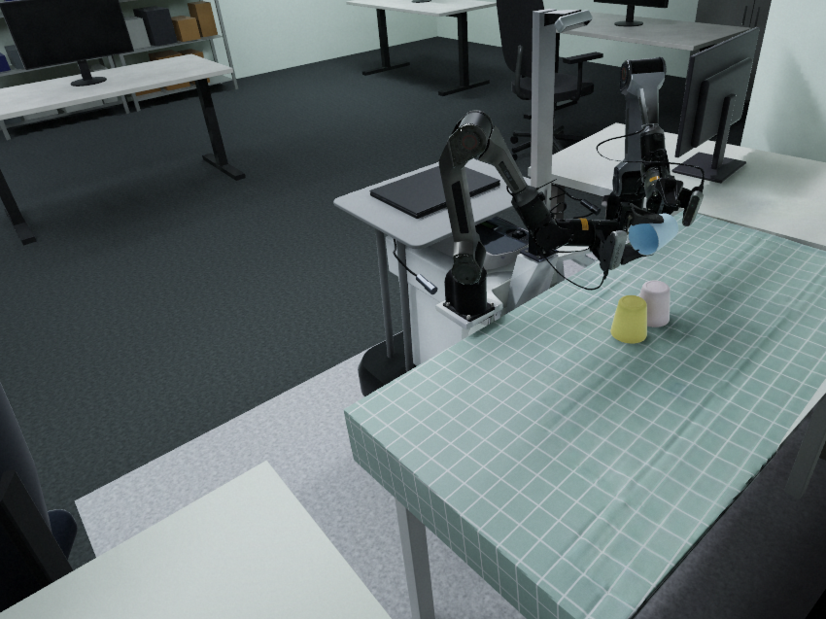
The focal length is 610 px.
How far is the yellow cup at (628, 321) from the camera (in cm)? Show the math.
Physical span ≈ 10.0 cm
Edge pixels: (628, 295), (628, 342)
Apparent span = 342 - 295 = 47 px
Distance = focal length × physical span / apparent span = 610 × 10.0 / 47 = 129.8 cm
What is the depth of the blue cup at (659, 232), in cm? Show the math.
Physical span ≈ 10.1 cm
Edge pixels: (630, 243), (678, 226)
Apparent span = √((678 - 630)² + (243 - 226)²) = 51 px
Distance = focal length × physical span / apparent span = 610 × 10.1 / 51 = 120.8 cm
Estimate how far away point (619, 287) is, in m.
1.480
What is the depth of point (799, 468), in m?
1.749
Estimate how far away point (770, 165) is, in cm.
206.0
